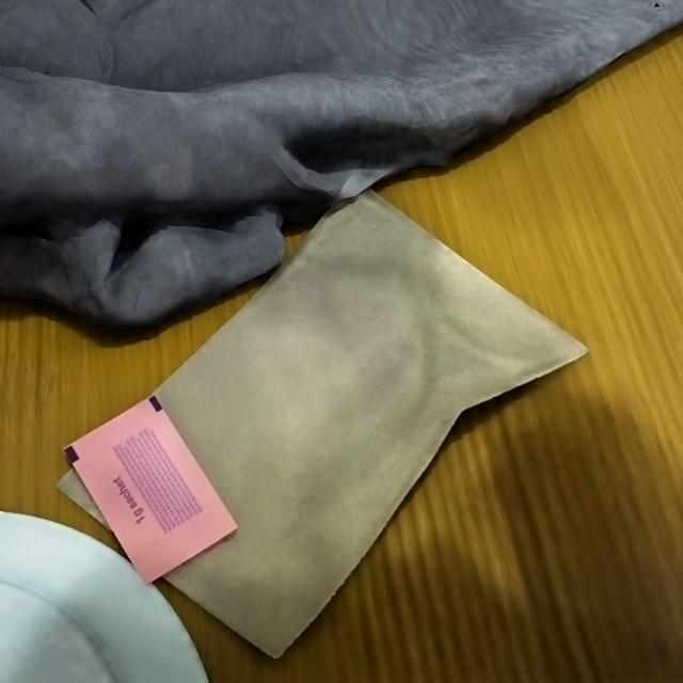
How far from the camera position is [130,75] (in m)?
0.45

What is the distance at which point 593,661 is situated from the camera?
1.066 ft

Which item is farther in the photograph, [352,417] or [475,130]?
[475,130]

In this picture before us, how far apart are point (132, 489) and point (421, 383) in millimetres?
102

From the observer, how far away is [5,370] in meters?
0.41

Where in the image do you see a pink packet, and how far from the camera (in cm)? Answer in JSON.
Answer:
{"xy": [175, 515], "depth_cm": 36.3}

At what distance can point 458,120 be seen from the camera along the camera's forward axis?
0.42 meters

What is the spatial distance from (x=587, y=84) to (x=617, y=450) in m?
0.17

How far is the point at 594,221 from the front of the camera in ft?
1.37

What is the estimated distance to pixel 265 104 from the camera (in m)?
0.41

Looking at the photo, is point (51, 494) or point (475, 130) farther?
point (475, 130)

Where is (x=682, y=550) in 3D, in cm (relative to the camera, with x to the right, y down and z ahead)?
(10.3, 6.3, 34.1)

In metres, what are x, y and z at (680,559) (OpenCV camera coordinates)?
(0.102, 0.066, 0.339)

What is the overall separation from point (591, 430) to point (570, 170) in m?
0.12

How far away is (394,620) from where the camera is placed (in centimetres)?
33.9

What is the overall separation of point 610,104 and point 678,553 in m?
0.19

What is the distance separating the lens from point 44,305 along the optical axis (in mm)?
426

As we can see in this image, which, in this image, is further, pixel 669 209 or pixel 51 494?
pixel 669 209

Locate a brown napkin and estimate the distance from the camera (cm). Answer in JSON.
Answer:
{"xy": [376, 307], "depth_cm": 40.5}
